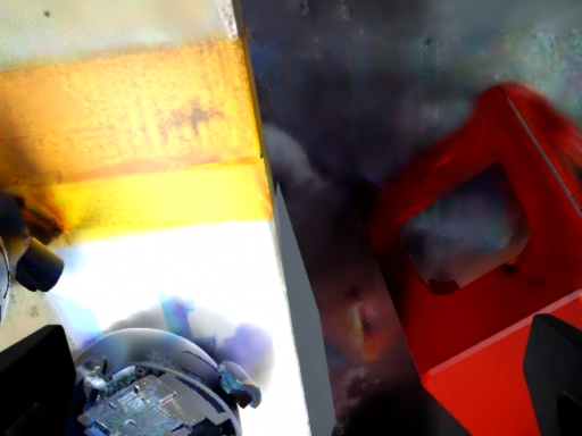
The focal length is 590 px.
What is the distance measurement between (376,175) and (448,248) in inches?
8.93

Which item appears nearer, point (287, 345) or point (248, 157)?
point (248, 157)

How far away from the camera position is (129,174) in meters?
0.256

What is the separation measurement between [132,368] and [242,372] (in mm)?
58

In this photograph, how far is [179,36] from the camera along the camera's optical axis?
22.6 cm

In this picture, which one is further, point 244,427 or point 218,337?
point 244,427

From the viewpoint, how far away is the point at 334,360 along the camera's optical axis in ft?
4.441

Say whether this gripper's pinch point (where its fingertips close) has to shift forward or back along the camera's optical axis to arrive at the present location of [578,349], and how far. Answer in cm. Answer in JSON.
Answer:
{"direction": "back", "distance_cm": 2.1}

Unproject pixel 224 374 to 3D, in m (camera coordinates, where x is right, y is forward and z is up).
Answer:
(-0.031, 0.276, -0.073)

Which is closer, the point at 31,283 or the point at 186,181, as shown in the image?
the point at 31,283

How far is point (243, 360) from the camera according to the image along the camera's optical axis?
315 mm

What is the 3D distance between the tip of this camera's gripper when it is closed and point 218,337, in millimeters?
199

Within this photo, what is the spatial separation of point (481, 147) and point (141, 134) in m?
0.772

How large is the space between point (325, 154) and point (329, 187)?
6.9cm

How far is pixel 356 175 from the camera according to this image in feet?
3.620

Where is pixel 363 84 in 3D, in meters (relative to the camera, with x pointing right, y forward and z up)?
(0.123, 1.012, 0.228)

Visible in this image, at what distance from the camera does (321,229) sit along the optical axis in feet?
3.829

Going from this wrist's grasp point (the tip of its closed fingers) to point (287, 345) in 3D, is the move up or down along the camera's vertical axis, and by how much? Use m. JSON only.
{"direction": "down", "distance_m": 0.042}

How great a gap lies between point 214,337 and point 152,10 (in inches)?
6.46

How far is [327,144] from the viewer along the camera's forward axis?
107.1cm

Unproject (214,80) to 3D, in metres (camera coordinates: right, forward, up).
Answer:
(-0.030, 0.234, 0.055)

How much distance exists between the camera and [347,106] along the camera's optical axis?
3.386ft

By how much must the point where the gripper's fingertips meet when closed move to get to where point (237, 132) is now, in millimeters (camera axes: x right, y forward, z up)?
(-24, 131, 60)

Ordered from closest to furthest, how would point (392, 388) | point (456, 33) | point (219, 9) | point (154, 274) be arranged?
point (219, 9), point (154, 274), point (456, 33), point (392, 388)

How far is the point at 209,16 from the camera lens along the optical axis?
22.2 centimetres

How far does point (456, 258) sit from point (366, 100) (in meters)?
0.393

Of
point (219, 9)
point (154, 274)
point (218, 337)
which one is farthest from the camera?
point (218, 337)
